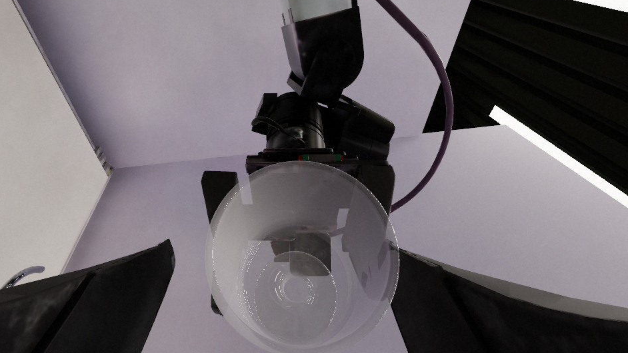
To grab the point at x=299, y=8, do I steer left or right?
right

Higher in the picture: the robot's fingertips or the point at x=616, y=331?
the robot's fingertips

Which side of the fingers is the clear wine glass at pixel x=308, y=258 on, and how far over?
right 0.7 inches

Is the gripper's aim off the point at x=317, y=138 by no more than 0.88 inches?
no

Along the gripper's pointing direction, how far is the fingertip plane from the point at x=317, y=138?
5.5 inches

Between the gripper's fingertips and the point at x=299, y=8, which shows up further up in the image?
the point at x=299, y=8

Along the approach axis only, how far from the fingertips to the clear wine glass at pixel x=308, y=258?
1.2 inches

